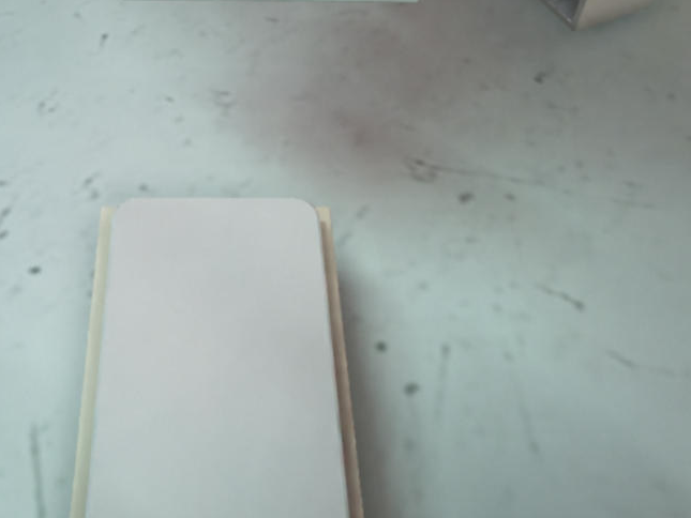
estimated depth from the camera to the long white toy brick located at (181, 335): 10.4 centimetres
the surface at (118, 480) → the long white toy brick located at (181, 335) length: 1.9 centimetres
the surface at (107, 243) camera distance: 11.7 centimetres
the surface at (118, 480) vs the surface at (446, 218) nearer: the surface at (118, 480)
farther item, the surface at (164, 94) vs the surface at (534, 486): the surface at (164, 94)
